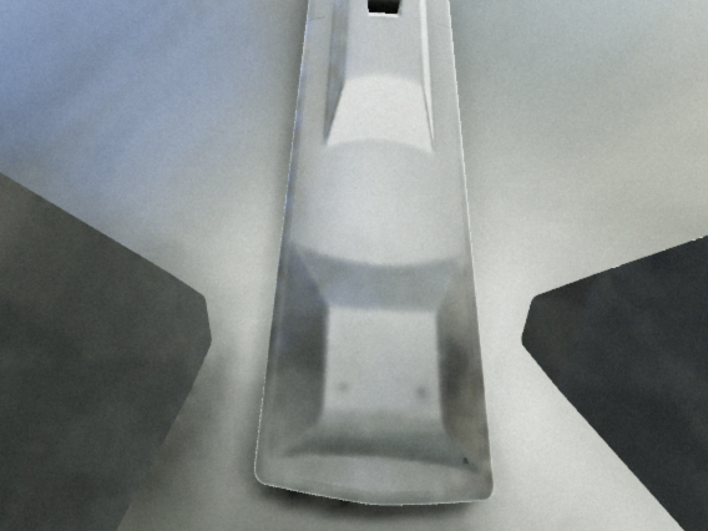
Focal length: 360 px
**Question:** Which is nearest the camera out of the spot at (345,323) and the spot at (363,140)?
[A] the spot at (345,323) [B] the spot at (363,140)
**Answer:** A

**Question:** The spot at (611,514) — depth?
[A] 3.5 inches [B] 1.2 inches [C] 2.0 inches
**Answer:** A

**Question:** Can you tell how far the spot at (228,180) is from the camera?
[A] 4.2 inches [B] 8.6 inches
**Answer:** A

**Question:** Depth estimate for the spot at (90,208), please.
[A] 3.9 inches [B] 5.9 inches [C] 9.0 inches
**Answer:** A

**Question:** The spot at (314,208) is how far from the camera?
[A] 3.5 inches [B] 2.3 inches
**Answer:** A

**Question:** How far apart, point to point, are the spot at (314,208) and the spot at (345,323)?
[A] 0.4 inches [B] 0.7 inches [C] 1.2 inches
**Answer:** C

**Question:** Check whether the distance from the camera to the spot at (173,258) is below 2 inches.
[A] No [B] Yes
**Answer:** A

**Question:** Can you measure the spot at (363,140) to the spot at (228,180)?
[A] 1.7 inches [B] 1.2 inches
**Answer:** A

